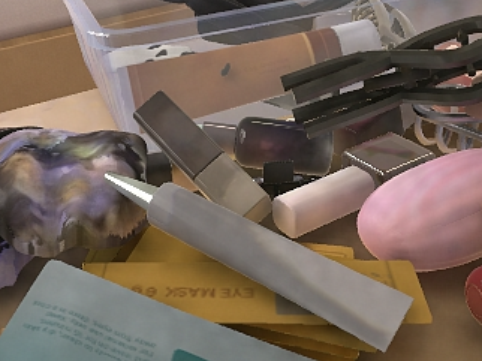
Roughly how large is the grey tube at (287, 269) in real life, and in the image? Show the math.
True size: about 12.1 cm
Edge pixels: (103, 177), (399, 325)
Apparent size = sqrt((399 - 103)^2 + (325 - 177)^2) = 331 px
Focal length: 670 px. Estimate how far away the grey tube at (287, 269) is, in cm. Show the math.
Distance = focal length * true size / apparent size = 670 * 12.1 / 331 = 24.5 cm
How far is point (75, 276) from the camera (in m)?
0.226
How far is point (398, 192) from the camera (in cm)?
25.8
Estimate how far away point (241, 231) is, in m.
0.238
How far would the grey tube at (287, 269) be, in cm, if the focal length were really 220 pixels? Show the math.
Distance = focal length * true size / apparent size = 220 * 12.1 / 331 = 8.0 cm
